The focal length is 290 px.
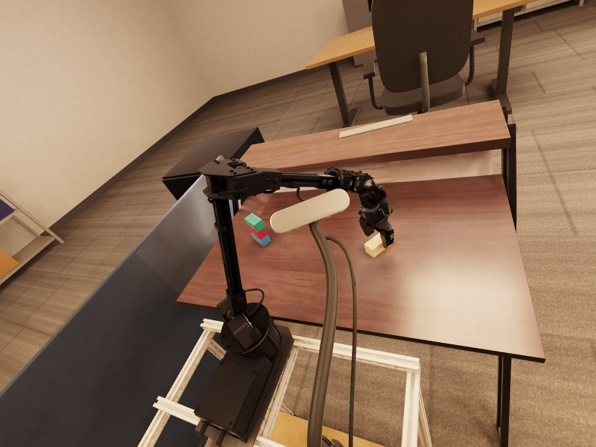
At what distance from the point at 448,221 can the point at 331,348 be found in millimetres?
542

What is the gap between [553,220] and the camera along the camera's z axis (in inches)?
54.26

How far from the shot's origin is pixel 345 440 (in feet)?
2.902

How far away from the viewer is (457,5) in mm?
1352

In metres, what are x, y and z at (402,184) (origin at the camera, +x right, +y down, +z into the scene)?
(0.302, -0.112, 0.826)

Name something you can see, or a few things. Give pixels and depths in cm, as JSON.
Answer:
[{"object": "paper", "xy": [383, 123], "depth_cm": 86.0}]

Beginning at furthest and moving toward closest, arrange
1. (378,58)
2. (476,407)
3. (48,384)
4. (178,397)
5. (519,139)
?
1. (519,139)
2. (378,58)
3. (476,407)
4. (48,384)
5. (178,397)

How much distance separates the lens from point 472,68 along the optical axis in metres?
1.724

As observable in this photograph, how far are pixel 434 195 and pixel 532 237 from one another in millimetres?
978

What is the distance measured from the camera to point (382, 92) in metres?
2.022

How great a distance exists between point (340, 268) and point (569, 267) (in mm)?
1164

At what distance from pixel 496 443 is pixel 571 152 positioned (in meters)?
1.646

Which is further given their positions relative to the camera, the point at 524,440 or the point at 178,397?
the point at 524,440

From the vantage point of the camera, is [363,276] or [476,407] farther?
[476,407]

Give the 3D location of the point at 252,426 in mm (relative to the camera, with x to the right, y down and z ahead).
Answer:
(-77, 339, 477)

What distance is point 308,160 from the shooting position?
0.856 m

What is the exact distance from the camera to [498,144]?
633 millimetres

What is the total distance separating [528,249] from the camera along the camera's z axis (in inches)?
51.75
